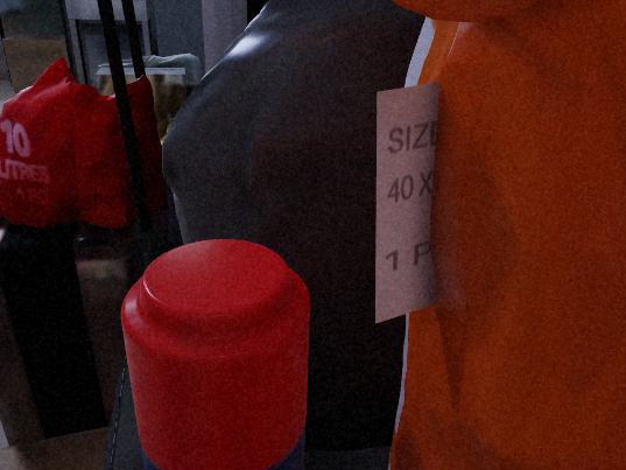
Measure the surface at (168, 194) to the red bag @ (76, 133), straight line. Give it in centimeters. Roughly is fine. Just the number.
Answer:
73
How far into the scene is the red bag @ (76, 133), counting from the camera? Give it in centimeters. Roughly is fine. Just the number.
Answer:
68
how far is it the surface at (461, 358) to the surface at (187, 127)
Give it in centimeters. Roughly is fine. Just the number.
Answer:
17
